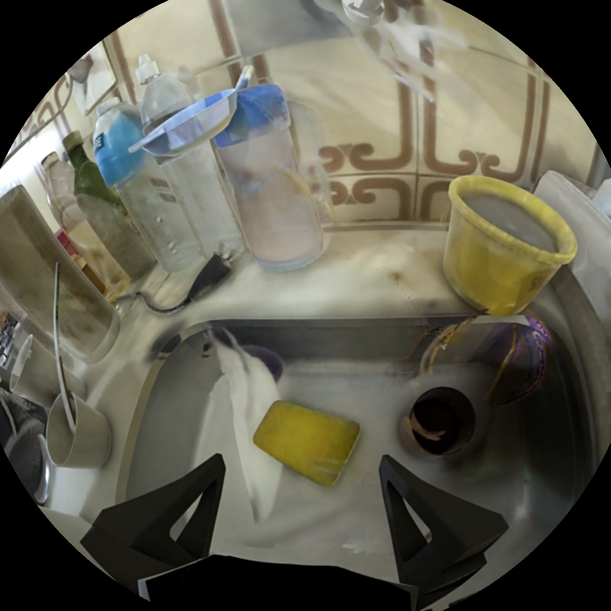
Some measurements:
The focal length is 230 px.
The yellow sponge at pixel <317, 443> — depth? Reply in plain English.
Answer: Estimated at 21.4 centimeters.
The cylindrical container at pixel <284, 209> — depth? Reply in plain English.
Answer: Estimated at 17.6 centimeters.
The yellow cup at pixel <519, 246> — depth? Reply in plain English.
Answer: Estimated at 8.8 centimeters.
